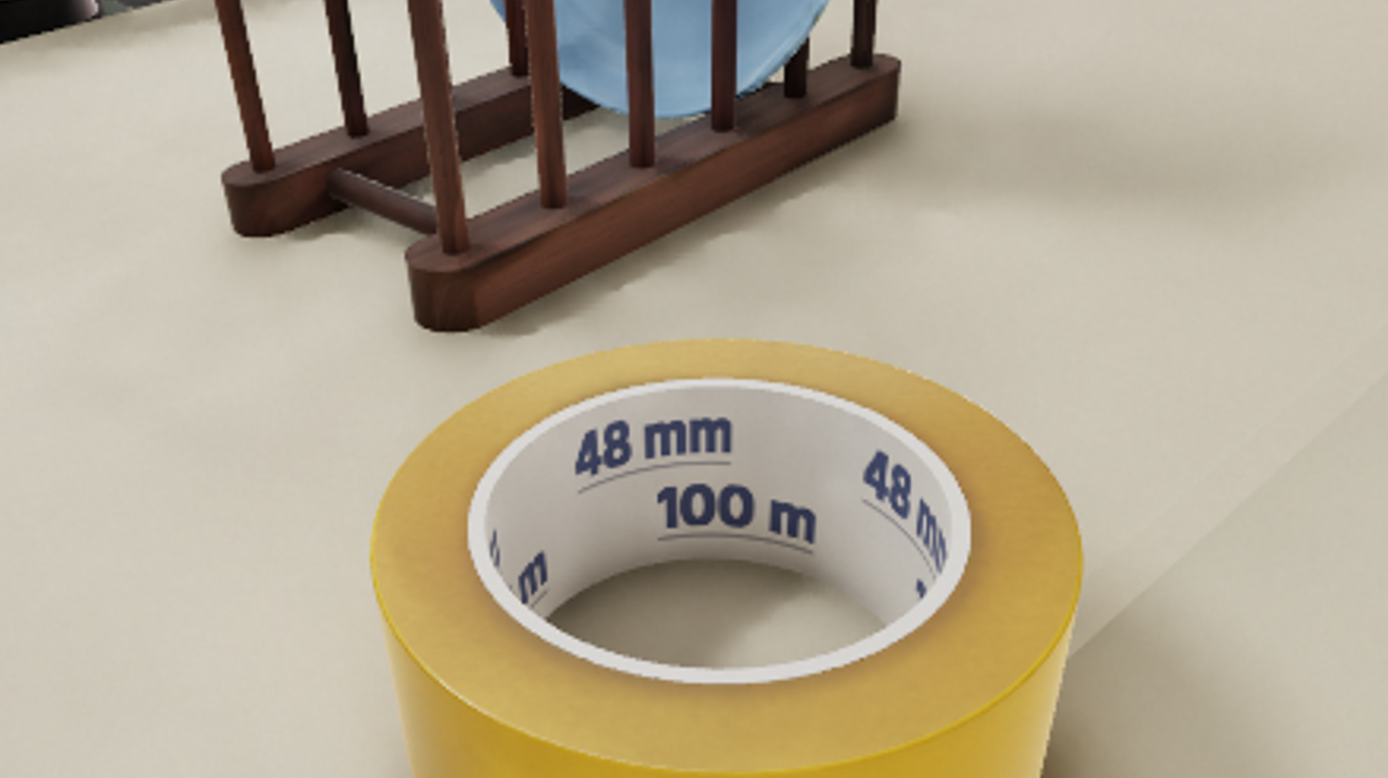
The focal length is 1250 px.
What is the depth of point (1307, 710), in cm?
21.4
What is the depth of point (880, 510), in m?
0.227
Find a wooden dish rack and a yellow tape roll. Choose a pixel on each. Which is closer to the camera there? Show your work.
Wooden dish rack: pixel (614, 200), depth ≈ 36.5 cm
Yellow tape roll: pixel (694, 447), depth ≈ 24.2 cm
Compare the depths: 24.2 < 36.5
Closer to the camera: yellow tape roll
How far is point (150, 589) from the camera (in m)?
0.265
